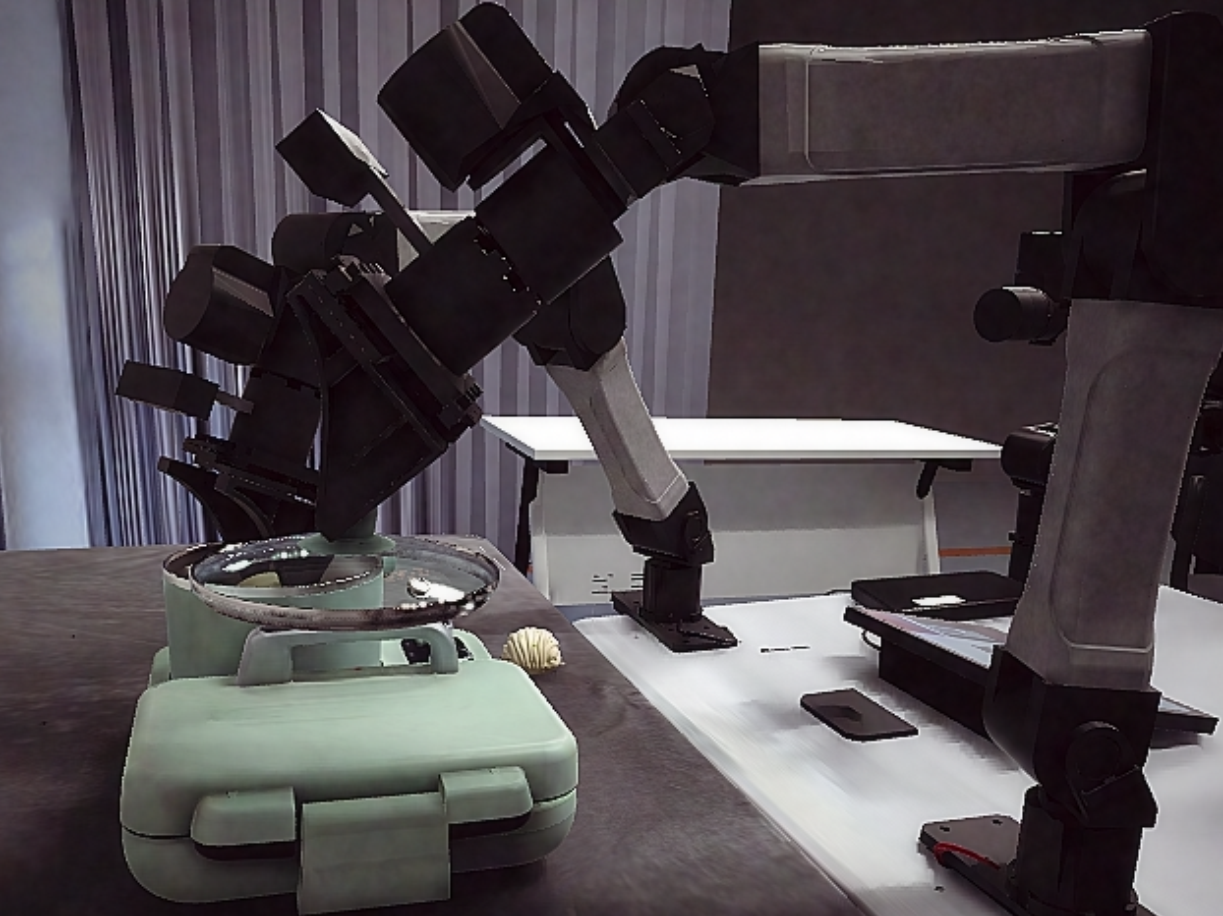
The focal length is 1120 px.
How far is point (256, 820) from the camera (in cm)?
58.0
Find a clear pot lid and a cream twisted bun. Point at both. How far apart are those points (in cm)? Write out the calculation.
Clear pot lid: at (362, 567), depth ≈ 54.2 cm
Cream twisted bun: at (524, 645), depth ≈ 101.9 cm
Gap in the image plane ≈ 9.0 cm
Depth gap = 101.9 - 54.2 = 47.7 cm
Distance = √(gap in the image plane² + depth gap²) = √(9.0² + 47.7²) = 48.5 cm
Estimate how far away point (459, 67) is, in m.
0.493
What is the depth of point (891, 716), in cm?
92.6
